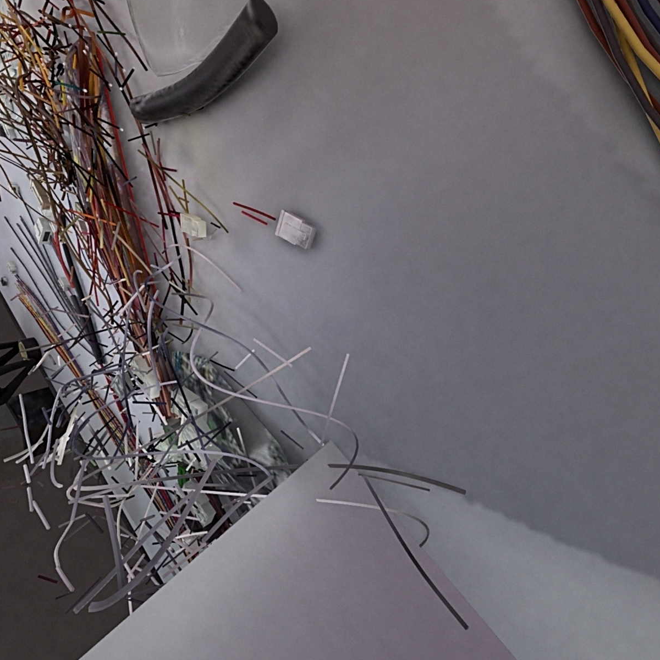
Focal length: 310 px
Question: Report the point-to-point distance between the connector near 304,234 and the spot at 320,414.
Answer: ~11.2cm

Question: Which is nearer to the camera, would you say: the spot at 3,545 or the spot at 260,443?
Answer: the spot at 260,443

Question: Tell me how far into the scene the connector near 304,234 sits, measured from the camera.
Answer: ~18.8cm

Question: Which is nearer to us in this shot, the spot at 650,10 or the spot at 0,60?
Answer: the spot at 650,10

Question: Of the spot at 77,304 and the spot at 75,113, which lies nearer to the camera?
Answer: the spot at 75,113

